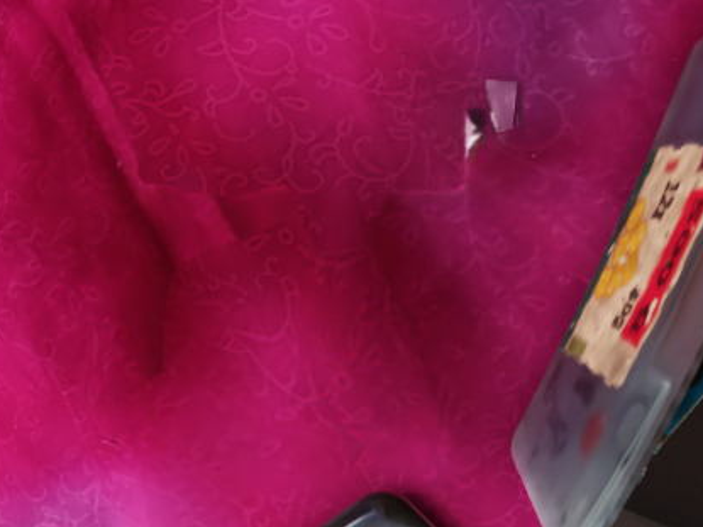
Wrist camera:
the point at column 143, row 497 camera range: 8.2 in
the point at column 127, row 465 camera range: 8.2 in
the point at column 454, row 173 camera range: 7.9 in
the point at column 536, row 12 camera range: 7.7 in
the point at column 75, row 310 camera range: 7.9 in
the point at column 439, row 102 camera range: 7.8 in
